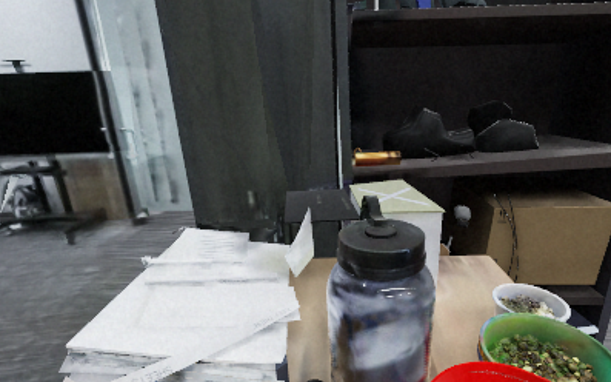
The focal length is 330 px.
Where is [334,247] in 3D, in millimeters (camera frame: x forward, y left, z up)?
(942, -86, -163)

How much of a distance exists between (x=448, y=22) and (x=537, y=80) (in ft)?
1.964

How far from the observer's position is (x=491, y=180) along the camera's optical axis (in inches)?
46.07

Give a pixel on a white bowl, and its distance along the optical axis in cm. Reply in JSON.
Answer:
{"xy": [537, 294], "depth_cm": 41.7}

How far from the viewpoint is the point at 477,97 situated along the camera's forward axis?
1.188 m

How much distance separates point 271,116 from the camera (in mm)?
846

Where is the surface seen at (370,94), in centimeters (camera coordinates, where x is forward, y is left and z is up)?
(123.5, -24.5, 35.9)

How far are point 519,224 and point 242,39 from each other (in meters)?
0.878

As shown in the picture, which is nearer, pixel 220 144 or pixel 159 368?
pixel 159 368

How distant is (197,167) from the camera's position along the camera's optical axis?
871 millimetres

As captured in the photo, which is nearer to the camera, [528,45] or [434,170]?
[434,170]

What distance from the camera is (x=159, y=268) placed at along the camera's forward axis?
50.8cm

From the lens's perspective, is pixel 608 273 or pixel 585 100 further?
pixel 585 100

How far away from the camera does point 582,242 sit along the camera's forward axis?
87.5 cm

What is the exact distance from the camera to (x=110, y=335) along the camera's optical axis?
0.379 meters

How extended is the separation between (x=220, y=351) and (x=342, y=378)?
6.38 inches

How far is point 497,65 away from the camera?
1153mm

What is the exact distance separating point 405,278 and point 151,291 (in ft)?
1.194
